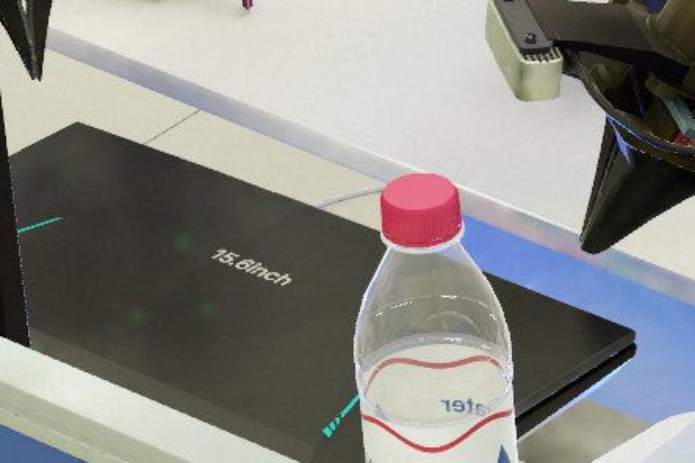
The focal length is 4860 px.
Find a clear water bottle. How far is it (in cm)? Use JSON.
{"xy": [446, 374], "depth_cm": 198.4}
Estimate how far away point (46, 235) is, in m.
2.361
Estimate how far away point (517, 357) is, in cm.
223.5
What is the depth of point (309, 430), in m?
2.182
